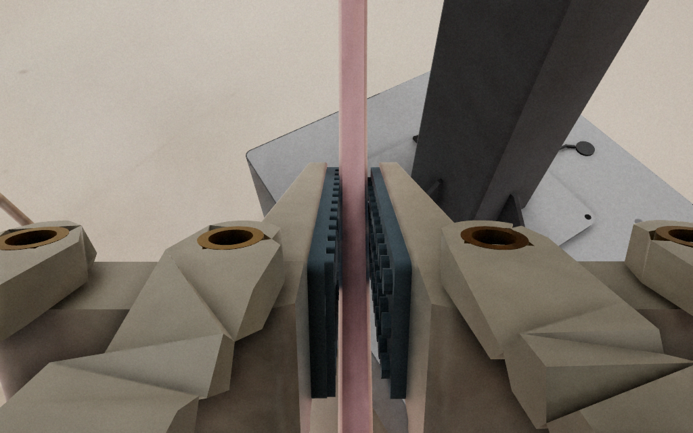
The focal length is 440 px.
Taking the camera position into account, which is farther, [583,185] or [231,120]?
[231,120]

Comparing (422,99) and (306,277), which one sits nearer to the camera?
(306,277)

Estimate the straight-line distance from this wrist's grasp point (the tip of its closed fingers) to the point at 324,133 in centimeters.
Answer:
62.2

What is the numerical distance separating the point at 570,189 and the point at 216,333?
2.320 ft

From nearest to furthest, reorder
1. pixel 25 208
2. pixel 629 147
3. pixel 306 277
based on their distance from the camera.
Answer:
pixel 306 277 < pixel 25 208 < pixel 629 147

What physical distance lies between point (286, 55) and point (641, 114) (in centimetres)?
95.5

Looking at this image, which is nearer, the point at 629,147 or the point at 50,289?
the point at 50,289

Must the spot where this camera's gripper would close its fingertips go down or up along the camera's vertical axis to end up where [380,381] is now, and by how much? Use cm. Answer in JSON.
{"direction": "down", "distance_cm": 20.7}

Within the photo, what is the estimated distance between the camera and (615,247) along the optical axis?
0.60 metres

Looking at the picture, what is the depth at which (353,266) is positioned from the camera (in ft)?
0.28

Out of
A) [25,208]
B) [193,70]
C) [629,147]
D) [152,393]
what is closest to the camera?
[152,393]

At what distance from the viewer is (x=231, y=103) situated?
116.1 centimetres

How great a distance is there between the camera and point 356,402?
0.249ft

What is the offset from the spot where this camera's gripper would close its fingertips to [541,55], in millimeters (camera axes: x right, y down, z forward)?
(148, -122, 237)

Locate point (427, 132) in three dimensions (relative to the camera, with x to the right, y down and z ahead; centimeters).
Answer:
(9.7, -10.1, 53.2)

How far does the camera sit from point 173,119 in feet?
3.71

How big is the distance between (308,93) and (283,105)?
79 millimetres

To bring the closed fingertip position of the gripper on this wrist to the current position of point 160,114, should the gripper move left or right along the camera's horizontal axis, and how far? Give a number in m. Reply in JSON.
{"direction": "left", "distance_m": 0.479}

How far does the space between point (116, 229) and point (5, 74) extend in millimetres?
674

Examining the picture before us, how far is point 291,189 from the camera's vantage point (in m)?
0.08

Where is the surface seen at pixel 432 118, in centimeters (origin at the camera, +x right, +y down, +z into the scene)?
(9.9, -11.2, 50.8)

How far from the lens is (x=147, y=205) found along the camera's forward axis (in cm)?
98.9

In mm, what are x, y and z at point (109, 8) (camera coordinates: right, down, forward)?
(-744, -653, 1392)

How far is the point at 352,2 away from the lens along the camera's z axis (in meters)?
0.09

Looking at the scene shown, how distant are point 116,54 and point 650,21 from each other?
1586 mm

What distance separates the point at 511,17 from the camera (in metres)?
0.35

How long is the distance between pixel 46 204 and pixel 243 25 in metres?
0.75
